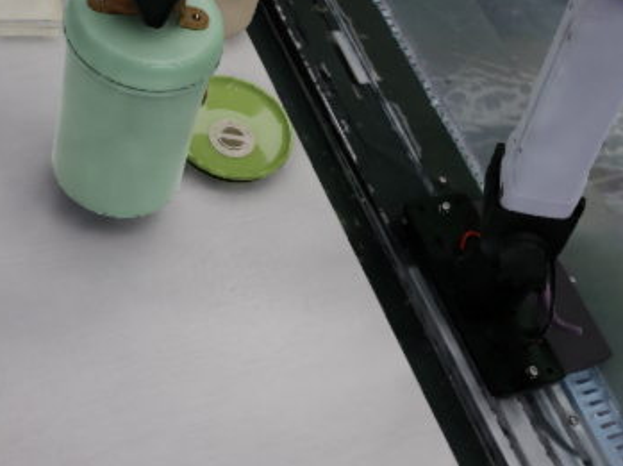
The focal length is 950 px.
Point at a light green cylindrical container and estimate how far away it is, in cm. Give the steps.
Location: (118, 177)
Edge pixels: (57, 123), (187, 156)
Size in the image = √((187 − 57)² + (156 − 123)²) = 134 px
True size ≈ 10.1 cm
Depth = focal length × true size ÷ size in the image = 950 × 10.1 ÷ 134 = 71.6 cm
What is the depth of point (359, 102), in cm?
92.8
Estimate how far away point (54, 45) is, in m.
0.864
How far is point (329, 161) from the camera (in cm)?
90.3
